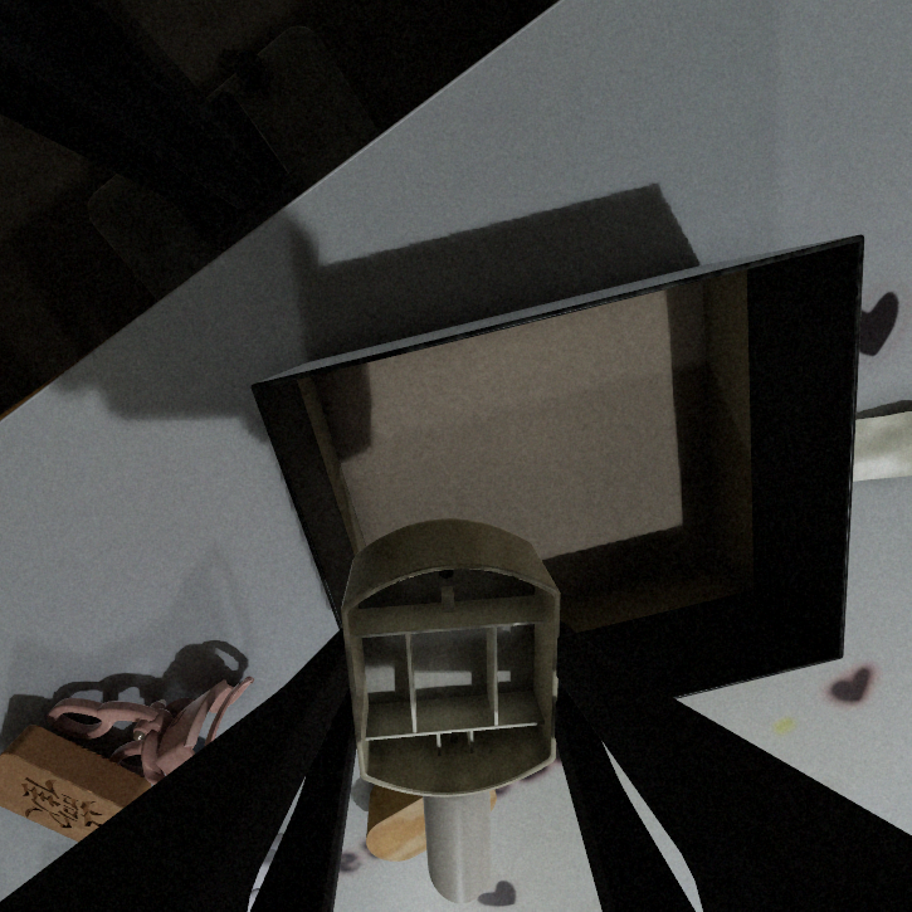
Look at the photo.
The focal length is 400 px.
Please state the horizontal and vertical adjustment that aligns the gripper's axis with the pink clamp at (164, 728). (in mm) Tell me briefly.
Just 145mm to the left and 129mm down.
How far in front of the tool tip does the pink clamp sit along the approach axis, ignoring sideways offset? (in mm) Tell me briefly.
Approximately 76mm.
